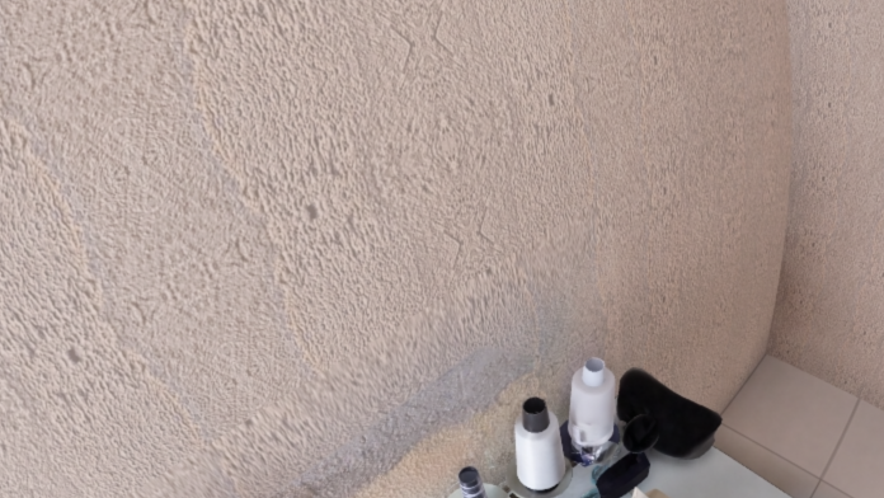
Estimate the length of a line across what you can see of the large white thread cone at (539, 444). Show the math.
Real size ≈ 7.2 cm
Edge pixels: (515, 446), (561, 443)
Size in the image = sqrt((561 - 515)^2 + (446 - 443)^2) = 46 px
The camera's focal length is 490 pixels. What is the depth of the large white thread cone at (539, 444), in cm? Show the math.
Depth = focal length * real size / size in the image = 490 * 7.2 / 46 = 76.7 cm
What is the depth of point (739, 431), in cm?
161.7
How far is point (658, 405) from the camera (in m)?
0.877
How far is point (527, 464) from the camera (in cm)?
74.6
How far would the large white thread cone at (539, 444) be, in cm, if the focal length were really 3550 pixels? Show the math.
Depth = focal length * real size / size in the image = 3550 * 7.2 / 46 = 555.7 cm
